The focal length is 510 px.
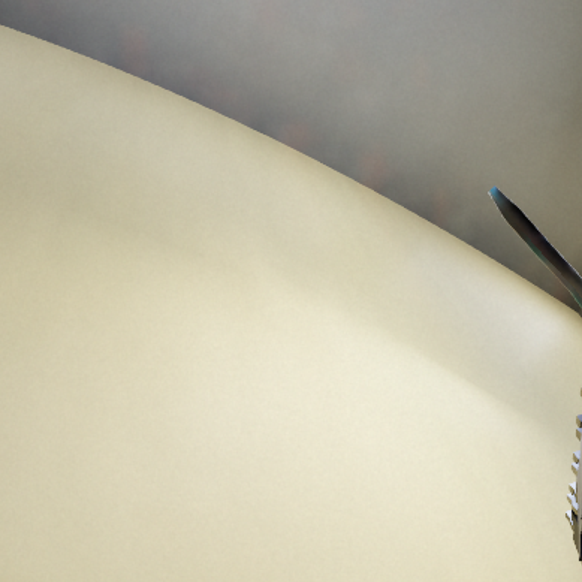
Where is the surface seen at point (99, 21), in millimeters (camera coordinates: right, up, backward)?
(-615, 832, -1367)

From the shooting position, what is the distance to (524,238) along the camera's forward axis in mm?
133

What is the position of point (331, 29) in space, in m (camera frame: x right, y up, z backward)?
(0.098, 0.843, -1.496)

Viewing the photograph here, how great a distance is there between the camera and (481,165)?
1857 millimetres

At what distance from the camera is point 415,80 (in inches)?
64.12

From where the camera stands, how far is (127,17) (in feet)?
4.520

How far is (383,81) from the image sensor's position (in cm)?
162.2

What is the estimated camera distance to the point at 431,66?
1.604 metres

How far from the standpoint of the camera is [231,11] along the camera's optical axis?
1422 mm

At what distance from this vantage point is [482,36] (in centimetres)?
154.8

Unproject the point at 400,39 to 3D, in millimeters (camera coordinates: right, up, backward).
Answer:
(327, 847, -1538)

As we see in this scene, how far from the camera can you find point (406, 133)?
1.747 metres
